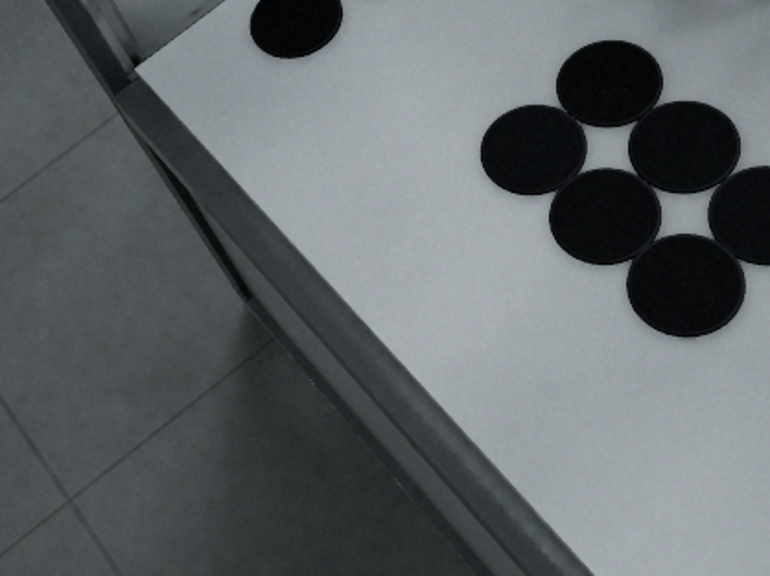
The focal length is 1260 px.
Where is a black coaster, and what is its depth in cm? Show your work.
Pixel: (606, 94)
Opposite edges: (556, 84), (663, 84)
Size in pixels = 663 − 556 = 107 px
True size ≈ 11.2 cm
Depth = focal length × true size ÷ size in pixels = 1260 × 11.2 ÷ 107 = 131.9 cm
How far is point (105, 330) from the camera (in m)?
2.23
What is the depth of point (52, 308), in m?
2.27
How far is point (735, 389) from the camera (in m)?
1.19
